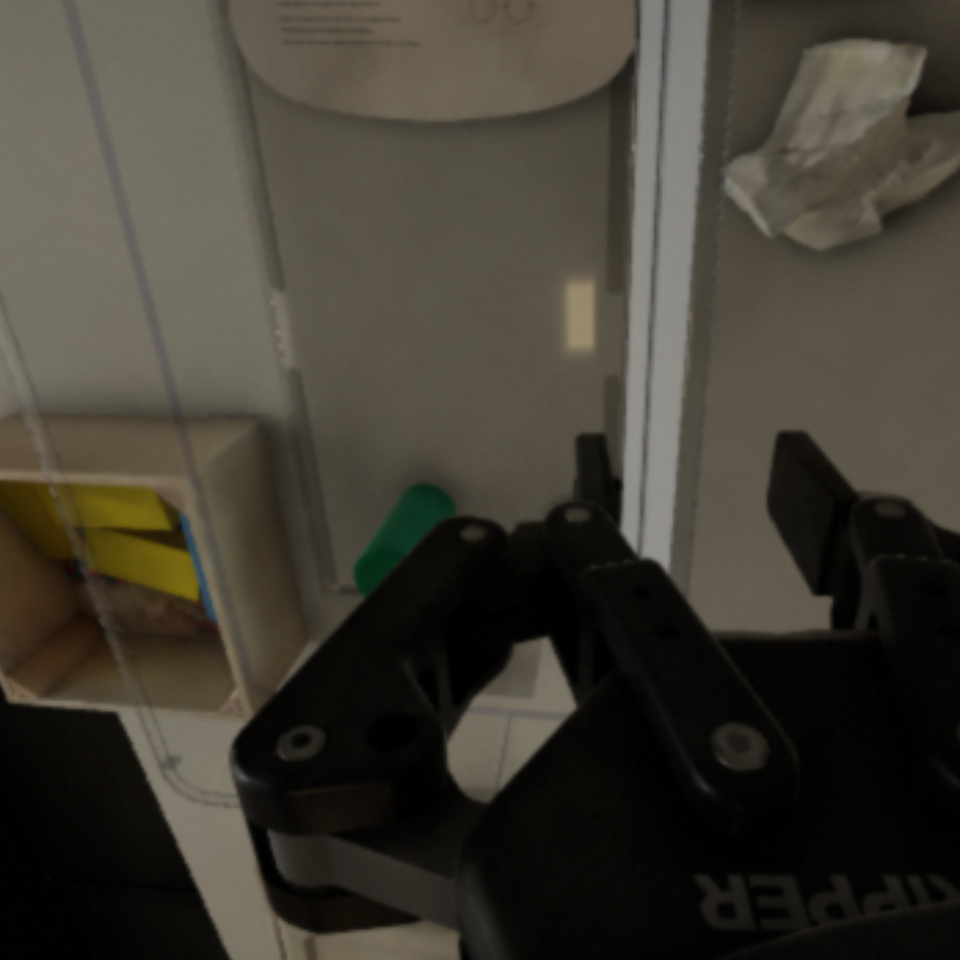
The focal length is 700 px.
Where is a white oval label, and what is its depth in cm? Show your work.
Position in the image: (376, 42)
Edges: (229, 12), (633, 12)
Size in pixels = 633 - 229 = 404 px
Real size: about 14.5 cm
Depth = focal length * real size / size in pixels = 700 * 14.5 / 404 = 25.1 cm
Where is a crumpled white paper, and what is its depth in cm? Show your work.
Position in the image: (873, 161)
Edges: (802, 55), (920, 198)
Size in pixels = sqrt((920 - 802)^2 + (198 - 55)^2) = 185 px
Real size: about 6.4 cm
Depth = focal length * real size / size in pixels = 700 * 6.4 / 185 = 24.2 cm
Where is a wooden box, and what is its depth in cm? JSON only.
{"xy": [31, 630], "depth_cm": 35.9}
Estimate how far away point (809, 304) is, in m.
0.277
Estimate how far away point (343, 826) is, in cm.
7.7
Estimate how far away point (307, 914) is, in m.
0.083
